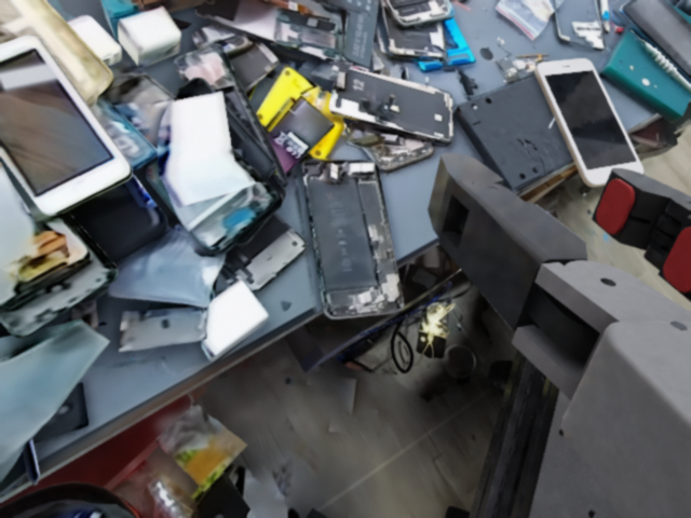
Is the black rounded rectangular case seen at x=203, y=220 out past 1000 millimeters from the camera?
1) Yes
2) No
2)
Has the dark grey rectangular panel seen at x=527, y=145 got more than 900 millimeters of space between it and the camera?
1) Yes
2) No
2)
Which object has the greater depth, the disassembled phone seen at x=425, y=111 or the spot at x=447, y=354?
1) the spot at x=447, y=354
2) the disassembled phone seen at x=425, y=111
1)
